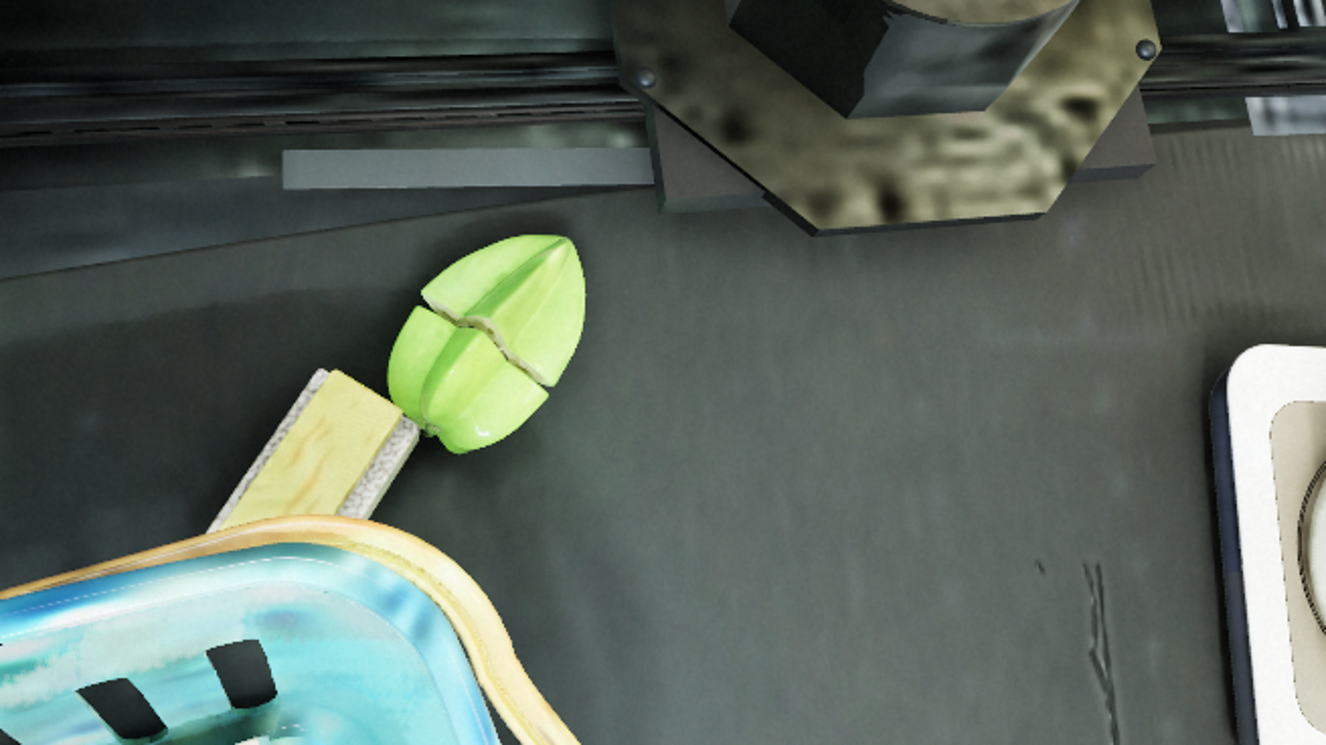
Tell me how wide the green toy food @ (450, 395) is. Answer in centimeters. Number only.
4.7
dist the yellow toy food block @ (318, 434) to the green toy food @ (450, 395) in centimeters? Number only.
4.0
